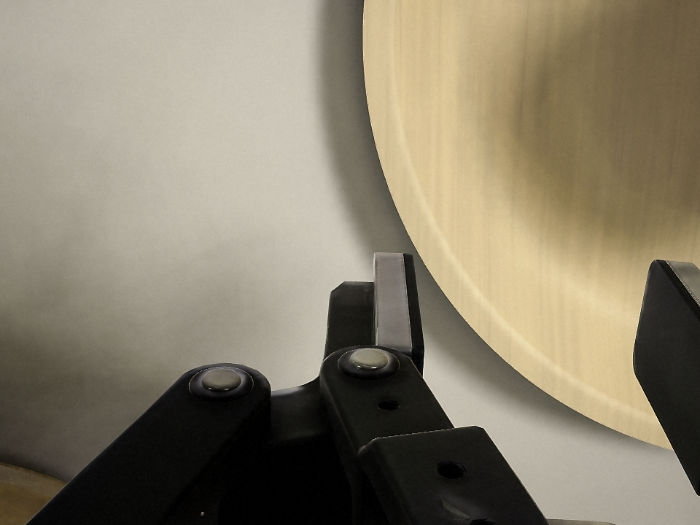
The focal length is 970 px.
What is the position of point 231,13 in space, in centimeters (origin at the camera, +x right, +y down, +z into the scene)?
(-3.3, -7.0, 27.2)

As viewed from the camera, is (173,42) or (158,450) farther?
(173,42)

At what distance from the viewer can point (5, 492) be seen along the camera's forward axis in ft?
1.11

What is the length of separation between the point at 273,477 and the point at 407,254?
5.5 centimetres

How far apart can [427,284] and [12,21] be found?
0.479ft

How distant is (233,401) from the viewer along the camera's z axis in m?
0.11

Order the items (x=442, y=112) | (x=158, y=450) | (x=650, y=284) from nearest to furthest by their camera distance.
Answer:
(x=158, y=450), (x=650, y=284), (x=442, y=112)

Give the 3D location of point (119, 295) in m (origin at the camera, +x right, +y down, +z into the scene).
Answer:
(-0.074, 0.011, 0.310)

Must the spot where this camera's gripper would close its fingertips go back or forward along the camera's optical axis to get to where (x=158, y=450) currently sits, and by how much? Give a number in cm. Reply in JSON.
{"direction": "back", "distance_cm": 6.6}

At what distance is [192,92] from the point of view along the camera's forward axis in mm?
281

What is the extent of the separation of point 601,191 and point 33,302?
18.1cm

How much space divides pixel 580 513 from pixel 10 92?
0.23m

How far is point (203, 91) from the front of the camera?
0.922 ft

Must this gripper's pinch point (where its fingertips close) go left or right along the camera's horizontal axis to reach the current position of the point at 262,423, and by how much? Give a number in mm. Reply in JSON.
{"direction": "left", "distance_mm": 40}

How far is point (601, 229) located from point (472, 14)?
73mm

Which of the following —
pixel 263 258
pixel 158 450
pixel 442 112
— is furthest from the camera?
pixel 263 258

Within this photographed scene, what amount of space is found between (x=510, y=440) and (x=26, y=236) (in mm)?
172

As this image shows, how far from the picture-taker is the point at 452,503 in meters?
0.09

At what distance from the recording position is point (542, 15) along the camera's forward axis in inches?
10.46

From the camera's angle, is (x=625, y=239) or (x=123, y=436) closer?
(x=123, y=436)

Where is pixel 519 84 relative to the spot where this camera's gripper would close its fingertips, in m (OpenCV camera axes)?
(0.018, -0.057, 0.104)

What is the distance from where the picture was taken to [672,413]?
14.9 cm

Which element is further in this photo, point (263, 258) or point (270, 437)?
point (263, 258)

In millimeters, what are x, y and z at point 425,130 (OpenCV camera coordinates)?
(21, -36, 267)

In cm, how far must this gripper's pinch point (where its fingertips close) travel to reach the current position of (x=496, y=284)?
11.0

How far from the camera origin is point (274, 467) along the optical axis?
0.378ft

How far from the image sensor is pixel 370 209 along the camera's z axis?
294 mm
